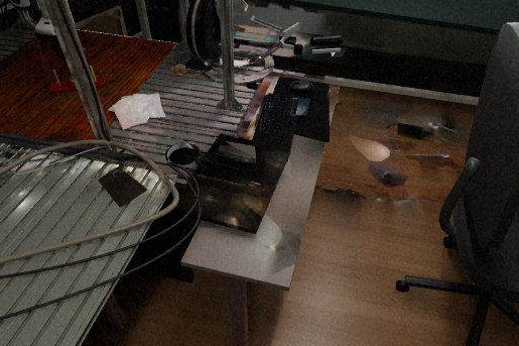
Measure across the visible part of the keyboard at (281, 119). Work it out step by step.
Real size ≈ 12.9 cm
Edges: (260, 115), (296, 123)
Size in the image = √((296 − 260)² + (123 − 115)²) = 37 px
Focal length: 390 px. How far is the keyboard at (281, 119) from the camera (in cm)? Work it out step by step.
Distance = focal length × real size ÷ size in the image = 390 × 12.9 ÷ 37 = 136.0 cm
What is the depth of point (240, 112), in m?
1.318
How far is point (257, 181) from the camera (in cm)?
105.3
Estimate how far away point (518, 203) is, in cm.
93.1
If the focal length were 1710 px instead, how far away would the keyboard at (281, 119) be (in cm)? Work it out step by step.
Distance = focal length × real size ÷ size in the image = 1710 × 12.9 ÷ 37 = 596.2 cm
